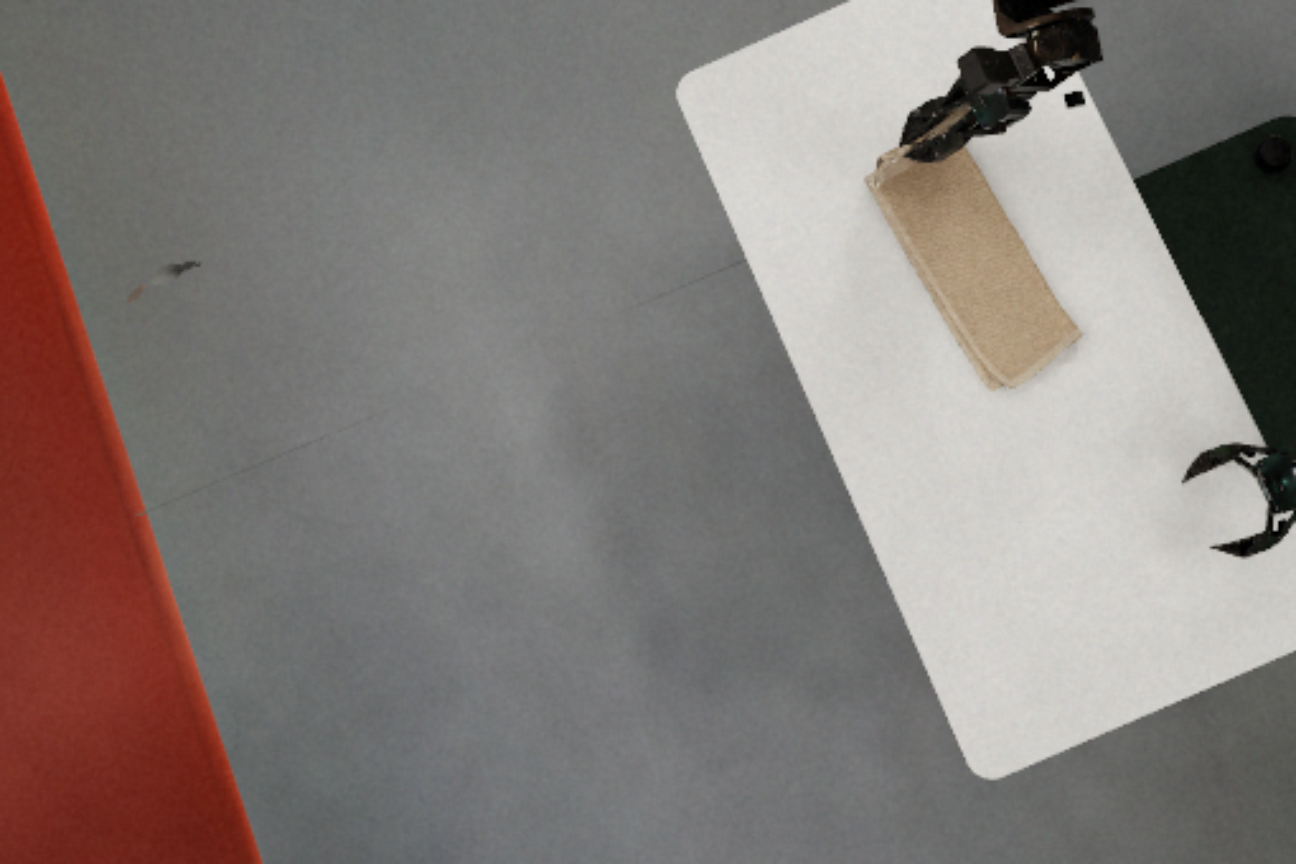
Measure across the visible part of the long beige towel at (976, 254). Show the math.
Actual size ≈ 16.7 cm
Edges: (923, 284), (1018, 232)
Size in pixels = √((1018 − 923)² + (284 − 232)²) = 108 px
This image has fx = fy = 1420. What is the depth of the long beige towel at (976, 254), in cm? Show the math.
Distance = focal length × actual size / size in pixels = 1420 × 16.7 / 108 = 219.6 cm
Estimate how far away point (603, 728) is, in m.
2.942
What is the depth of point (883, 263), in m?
2.225
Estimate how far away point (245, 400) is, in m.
3.140
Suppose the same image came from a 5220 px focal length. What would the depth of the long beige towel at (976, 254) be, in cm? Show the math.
Distance = focal length × actual size / size in pixels = 5220 × 16.7 / 108 = 807.2 cm
